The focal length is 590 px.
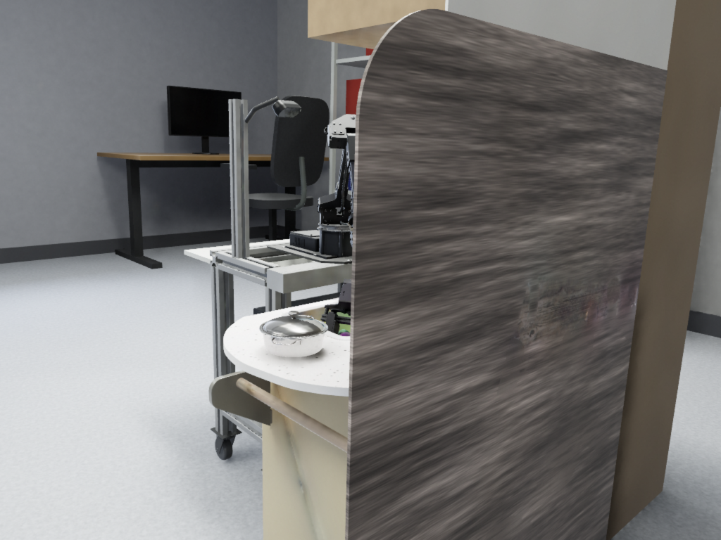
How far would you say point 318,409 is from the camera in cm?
94.3

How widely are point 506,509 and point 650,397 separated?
56.3 cm

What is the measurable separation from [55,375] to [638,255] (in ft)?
6.35

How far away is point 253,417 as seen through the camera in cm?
102.3

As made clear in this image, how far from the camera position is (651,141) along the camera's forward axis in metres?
1.08

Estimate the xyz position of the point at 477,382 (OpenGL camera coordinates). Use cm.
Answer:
(16.4, -15.8, -82.2)

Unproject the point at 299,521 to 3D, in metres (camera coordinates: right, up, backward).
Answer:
(-0.106, -0.440, -1.026)

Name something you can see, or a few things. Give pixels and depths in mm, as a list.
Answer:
- steel lid (283, 324): 824 mm
- silver metal pot (308, 342): 813 mm

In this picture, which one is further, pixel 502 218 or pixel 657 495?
pixel 657 495

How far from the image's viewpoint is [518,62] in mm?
757

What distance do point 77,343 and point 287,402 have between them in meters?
1.76

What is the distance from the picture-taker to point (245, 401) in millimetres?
1005

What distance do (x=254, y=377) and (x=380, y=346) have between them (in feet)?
1.34

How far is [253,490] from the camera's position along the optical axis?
56.68 inches

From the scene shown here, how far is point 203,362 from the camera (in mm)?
2257

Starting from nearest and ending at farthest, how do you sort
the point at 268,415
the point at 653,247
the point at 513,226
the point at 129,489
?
the point at 513,226, the point at 268,415, the point at 653,247, the point at 129,489

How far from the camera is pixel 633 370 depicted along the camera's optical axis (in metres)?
1.21

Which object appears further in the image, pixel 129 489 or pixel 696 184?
pixel 129 489
